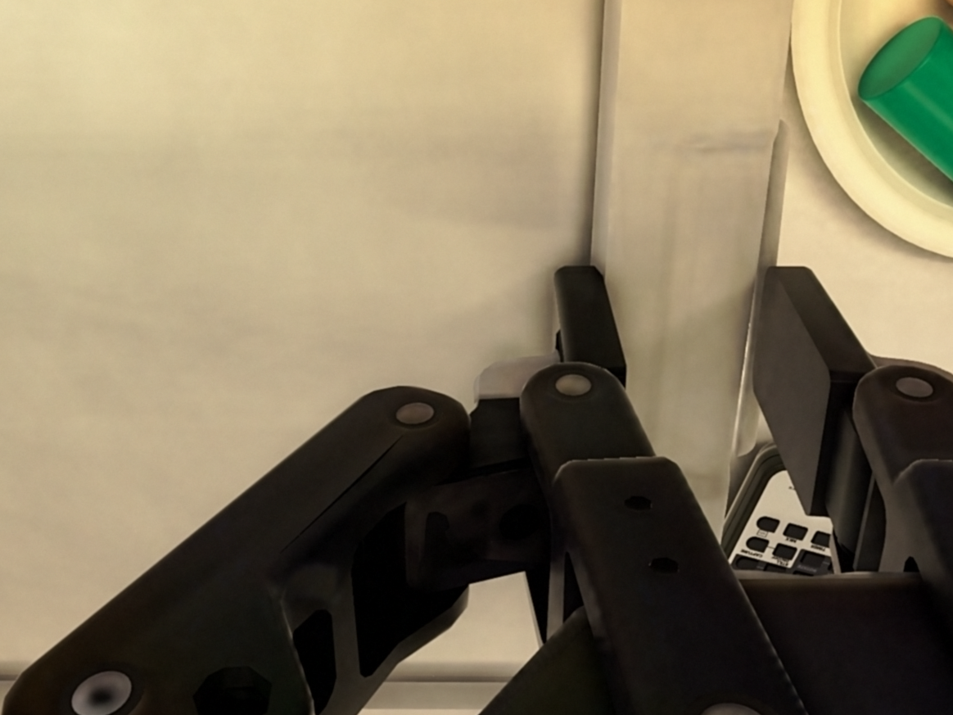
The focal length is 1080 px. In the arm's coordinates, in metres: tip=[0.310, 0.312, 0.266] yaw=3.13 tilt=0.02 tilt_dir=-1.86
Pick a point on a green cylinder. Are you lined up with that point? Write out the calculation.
Green cylinder: pixel (923, 101)
Where the gripper would land: (577, 81)
Offset right in the picture ≈ 0.092 m
Offset up in the picture ≈ 0.002 m
Picture right, in the arm's axes = (cos(yaw), sin(yaw)) = (cos(3.13), sin(3.13)) = (-1.000, 0.012)
Picture up, in the arm's axes = (-sin(yaw), cos(yaw)) = (-0.012, -1.000)
Move = offset right × picture right + offset up × picture up = 0.092 × (-1.000, 0.012) + 0.002 × (-0.012, -1.000) = (-0.092, -0.001) m
New position = tip + move = (0.310, 0.312) + (-0.092, -0.001) = (0.218, 0.311) m
Length of the move = √((-0.092)² + (-0.001)²) = 0.092 m
Lined up (within 0.02 m)? 0.092 ≥ 0.02, so no
